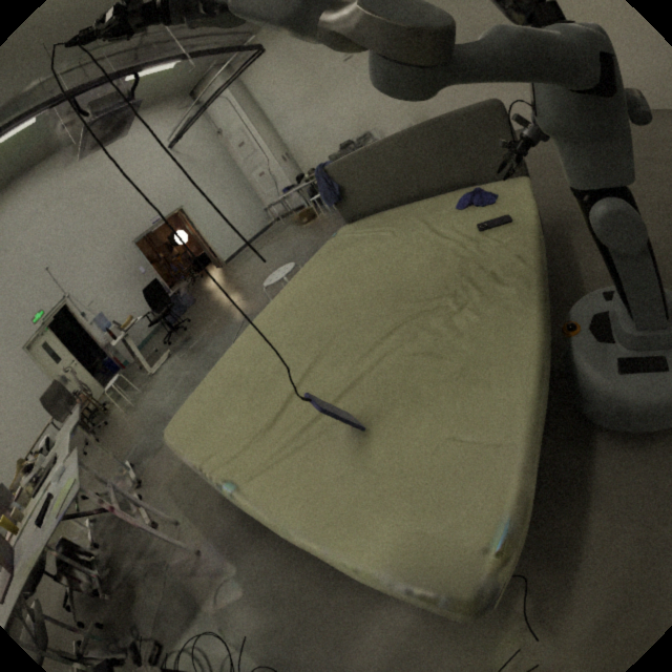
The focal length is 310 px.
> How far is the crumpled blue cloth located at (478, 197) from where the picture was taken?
136.3 cm.
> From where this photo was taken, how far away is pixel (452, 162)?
159.4 cm.
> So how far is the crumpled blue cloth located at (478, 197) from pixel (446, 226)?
26.1 cm.
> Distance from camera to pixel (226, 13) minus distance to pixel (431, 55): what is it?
6.3 cm.
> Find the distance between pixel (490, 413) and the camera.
58.0 cm.
